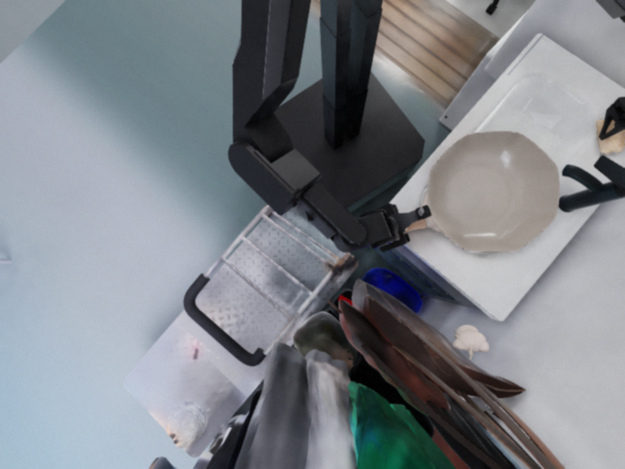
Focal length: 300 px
Is it more than 47 in from the camera to the black tap at pixel (616,170)?
Answer: nope
How much further from the lens than the brown leather bag at pixel (420,346) is the spot at (223,195)?
Answer: 43.3 in
In this picture, how far from the camera is the spot at (71,311)?
Answer: 64.5 in
How far does the camera sit from the beige pan at pixel (494,213)?
Answer: 32.1 in
